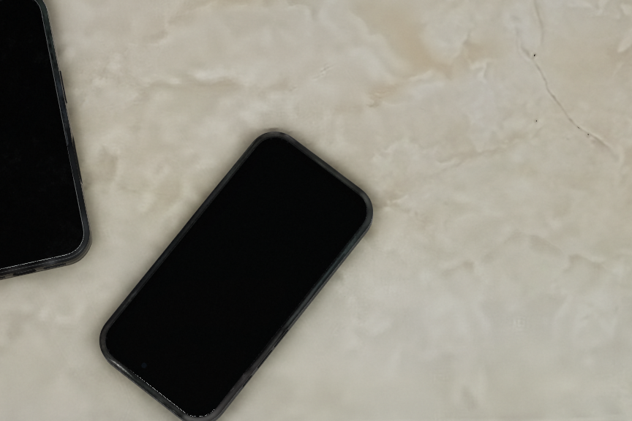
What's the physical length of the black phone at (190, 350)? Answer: At its longest, the black phone at (190, 350) measures roughly 0.145 metres.
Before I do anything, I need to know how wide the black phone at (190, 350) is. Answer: A grasp on the black phone at (190, 350) requires a jaw opening of about 0.069 metres.
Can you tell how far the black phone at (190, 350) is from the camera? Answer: Relative to the camera, the black phone at (190, 350) sits at a depth of 1.198 metres.
